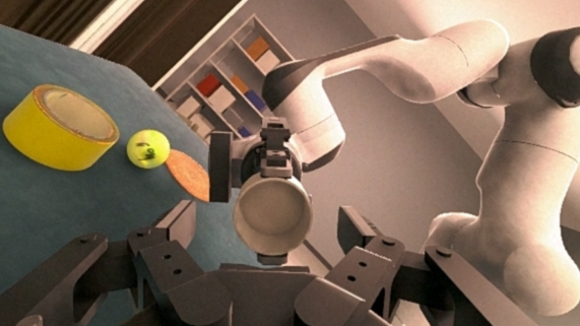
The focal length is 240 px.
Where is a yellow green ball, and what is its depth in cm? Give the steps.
Position in the image: (141, 146)
Edges: (148, 130), (148, 168)
Size in the image = 168 - 130 = 38 px
True size ≈ 6.3 cm
Depth = focal length * true size / size in the image = 240 * 6.3 / 38 = 39.8 cm
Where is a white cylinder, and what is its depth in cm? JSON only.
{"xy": [276, 226], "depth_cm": 19.0}
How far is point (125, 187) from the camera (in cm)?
34.9
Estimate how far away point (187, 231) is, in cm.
13.2
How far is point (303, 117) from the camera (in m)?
0.382
